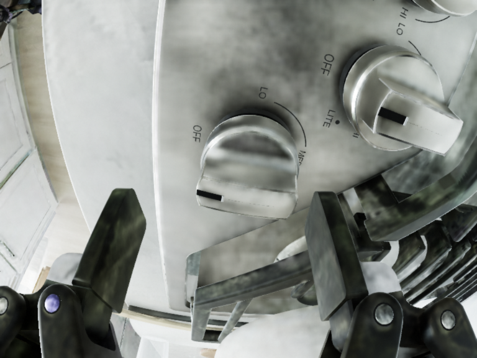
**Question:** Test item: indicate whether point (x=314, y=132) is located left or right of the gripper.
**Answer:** Right.

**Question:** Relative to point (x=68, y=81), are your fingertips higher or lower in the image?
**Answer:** Lower.

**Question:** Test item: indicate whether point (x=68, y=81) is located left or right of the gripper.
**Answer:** Left.

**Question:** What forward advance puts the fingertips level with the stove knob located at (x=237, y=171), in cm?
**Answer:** 0.8cm.

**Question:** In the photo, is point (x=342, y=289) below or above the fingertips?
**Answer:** Below.

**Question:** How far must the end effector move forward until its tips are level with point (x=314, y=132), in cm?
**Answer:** 3.7cm.

